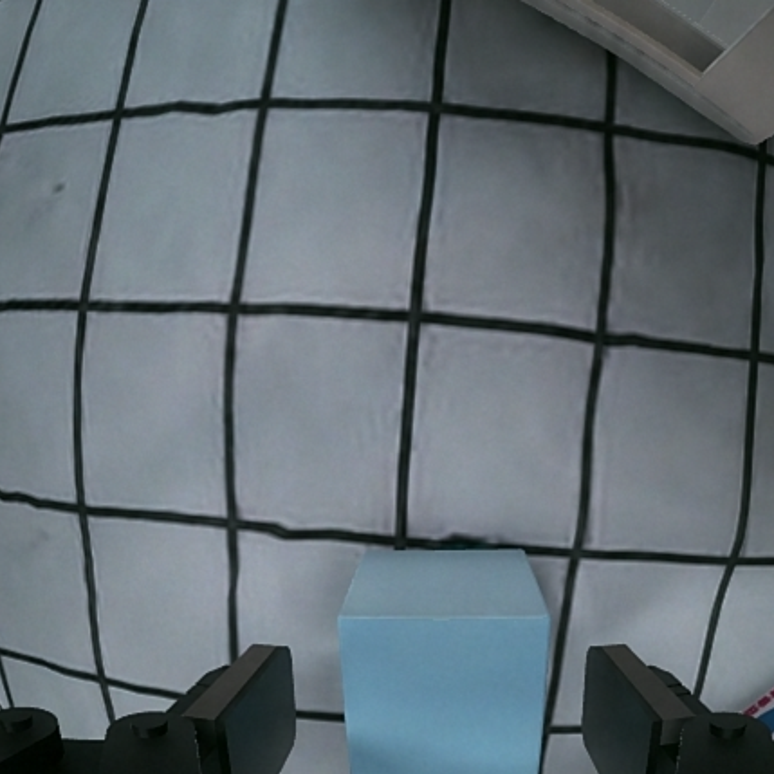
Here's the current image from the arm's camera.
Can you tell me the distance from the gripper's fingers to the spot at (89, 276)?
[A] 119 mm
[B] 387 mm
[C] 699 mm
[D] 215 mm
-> A
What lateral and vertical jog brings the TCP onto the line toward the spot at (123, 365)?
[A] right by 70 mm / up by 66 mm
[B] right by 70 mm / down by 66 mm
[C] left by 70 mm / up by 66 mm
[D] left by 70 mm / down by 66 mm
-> C
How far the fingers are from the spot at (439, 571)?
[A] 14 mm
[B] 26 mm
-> B
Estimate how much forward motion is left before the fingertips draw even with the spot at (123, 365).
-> 12 mm
